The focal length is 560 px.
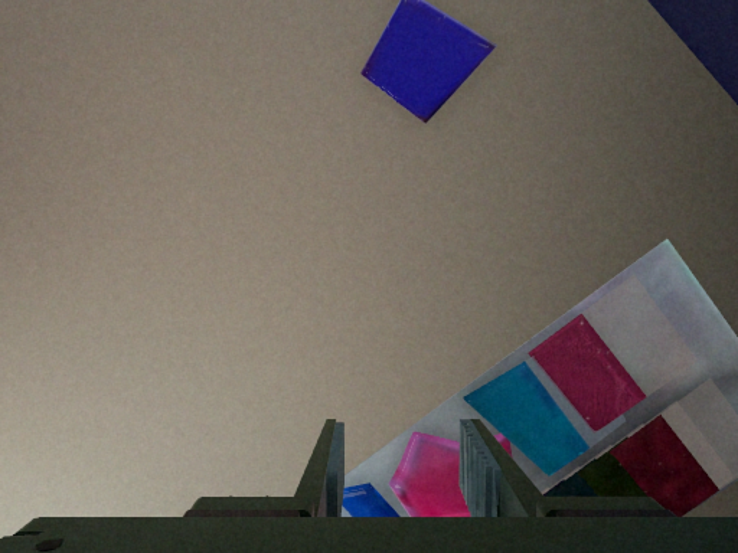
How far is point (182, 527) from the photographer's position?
101 millimetres

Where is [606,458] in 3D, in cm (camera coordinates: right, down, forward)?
(13.0, 10.0, 30.5)

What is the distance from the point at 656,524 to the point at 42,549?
10.8 cm

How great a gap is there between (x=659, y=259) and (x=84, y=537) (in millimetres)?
272

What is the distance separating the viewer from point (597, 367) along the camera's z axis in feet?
0.955

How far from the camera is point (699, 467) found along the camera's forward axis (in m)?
0.308

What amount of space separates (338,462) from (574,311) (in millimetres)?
175

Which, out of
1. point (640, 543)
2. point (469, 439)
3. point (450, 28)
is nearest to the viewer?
point (640, 543)

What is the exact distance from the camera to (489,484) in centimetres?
15.5

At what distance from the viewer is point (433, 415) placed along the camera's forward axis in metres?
0.303

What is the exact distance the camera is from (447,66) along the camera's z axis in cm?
25.1

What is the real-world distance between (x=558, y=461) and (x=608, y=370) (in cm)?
5.7

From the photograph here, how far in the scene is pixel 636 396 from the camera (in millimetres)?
296

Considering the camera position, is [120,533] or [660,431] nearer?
[120,533]

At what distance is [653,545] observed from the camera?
0.313ft

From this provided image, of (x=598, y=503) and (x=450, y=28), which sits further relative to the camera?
(x=450, y=28)

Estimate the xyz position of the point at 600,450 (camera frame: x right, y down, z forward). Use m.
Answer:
(0.128, 0.096, 0.309)

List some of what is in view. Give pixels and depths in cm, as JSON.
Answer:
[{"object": "blue packet", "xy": [436, 46], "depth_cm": 24.9}]
